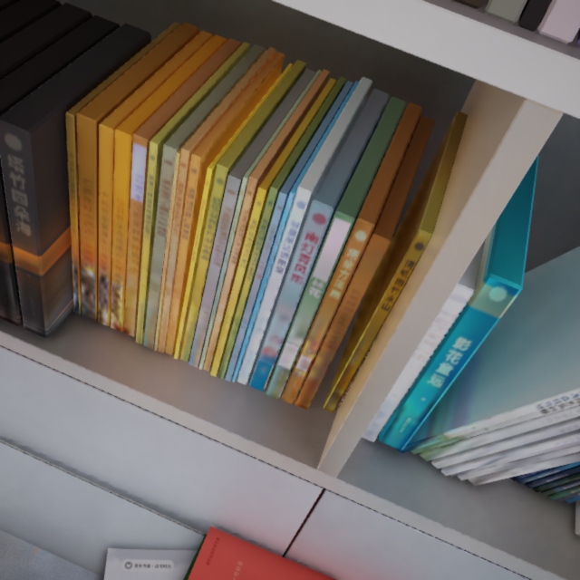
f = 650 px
The shelved book located at (43, 297) is how far from the camera? Give it in inches. 20.6in
Is the spot at (342, 33) at a shallower depth than the spot at (396, 207)? (yes/no) No
Compare the depth of the spot at (378, 575) and the spot at (171, 199). Which is farther? The spot at (378, 575)
How much further from the camera does the spot at (530, 484) appear to be than the spot at (400, 12)? Give it in inches. 11.6in
Compute the depth of the spot at (410, 165) in camera coordinates. Give it in inches. 18.9in
Please give distance of the spot at (342, 33) from the shelved book located at (43, 297). Give it in inches. 14.3in
